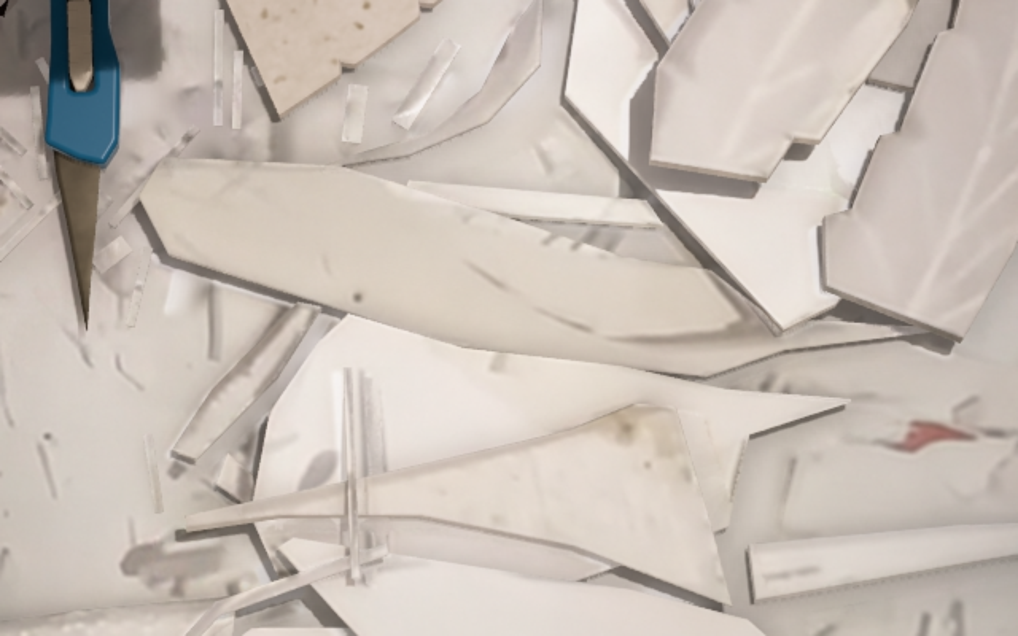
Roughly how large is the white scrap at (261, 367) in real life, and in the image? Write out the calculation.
Actual size ≈ 7.3 cm
Edges: (177, 453), (320, 307)
Apparent size = sqrt((320 - 177)^2 + (453 - 307)^2) = 204 px
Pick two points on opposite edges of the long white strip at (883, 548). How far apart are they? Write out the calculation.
Actual size ≈ 1.8 cm
Edges: (882, 531), (887, 580)
Apparent size = sqrt((887 - 882)^2 + (580 - 531)^2) = 49 px
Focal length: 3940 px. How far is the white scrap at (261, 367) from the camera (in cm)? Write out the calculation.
Depth = focal length * actual size / apparent size = 3940 * 7.3 / 204 = 141.0 cm
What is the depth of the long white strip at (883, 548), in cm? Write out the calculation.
Depth = focal length * actual size / apparent size = 3940 * 1.8 / 49 = 144.7 cm
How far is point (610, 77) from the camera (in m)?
1.421
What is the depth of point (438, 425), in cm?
139.9
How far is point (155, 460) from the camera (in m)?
1.408
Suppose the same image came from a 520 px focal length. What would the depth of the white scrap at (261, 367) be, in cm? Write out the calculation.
Depth = focal length * actual size / apparent size = 520 * 7.3 / 204 = 18.6 cm
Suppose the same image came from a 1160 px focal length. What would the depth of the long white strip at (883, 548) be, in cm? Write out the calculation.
Depth = focal length * actual size / apparent size = 1160 * 1.8 / 49 = 42.6 cm
